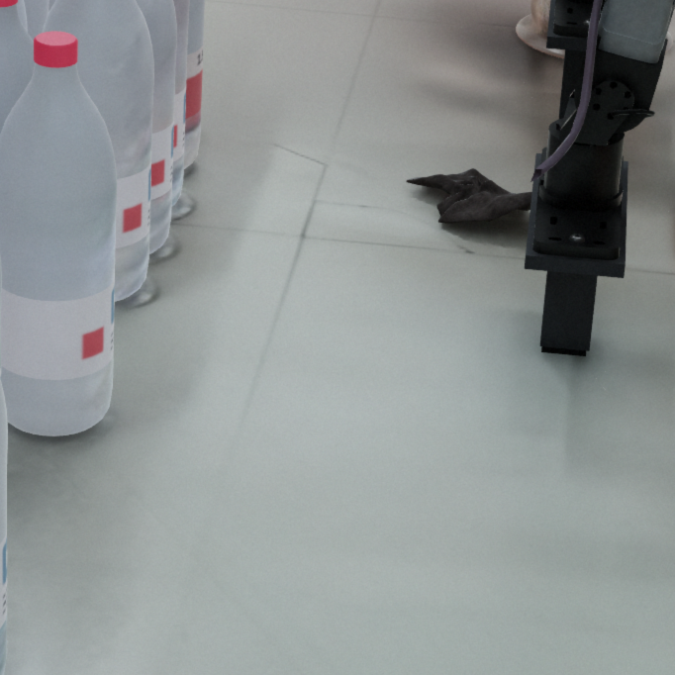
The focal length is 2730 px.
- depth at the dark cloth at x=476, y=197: 2.54 meters.
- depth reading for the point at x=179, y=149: 2.50 meters.
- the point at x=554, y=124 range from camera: 2.25 meters.
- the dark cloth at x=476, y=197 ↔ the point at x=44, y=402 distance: 0.59 meters.
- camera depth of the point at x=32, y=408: 2.12 meters.
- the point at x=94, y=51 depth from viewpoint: 2.24 meters.
